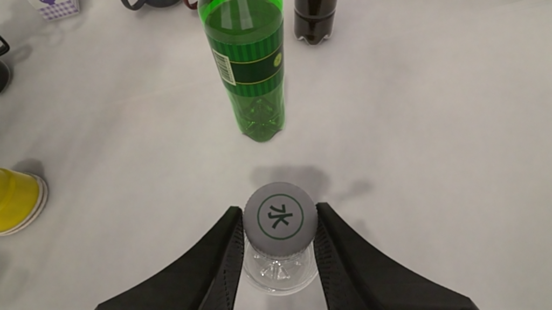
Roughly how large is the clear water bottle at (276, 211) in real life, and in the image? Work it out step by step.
Real span ≈ 3.1 cm
Edges: (263, 185), (298, 255)
Apparent span = sqrt((298 - 263)^2 + (255 - 185)^2) = 78 px
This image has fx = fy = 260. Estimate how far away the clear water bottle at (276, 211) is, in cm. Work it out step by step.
Depth = focal length * real span / apparent span = 260 * 3.1 / 78 = 10.3 cm
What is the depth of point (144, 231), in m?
0.284
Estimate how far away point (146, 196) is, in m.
0.301
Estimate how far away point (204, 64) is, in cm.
38.6
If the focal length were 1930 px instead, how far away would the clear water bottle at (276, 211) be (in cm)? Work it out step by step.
Depth = focal length * real span / apparent span = 1930 * 3.1 / 78 = 76.7 cm
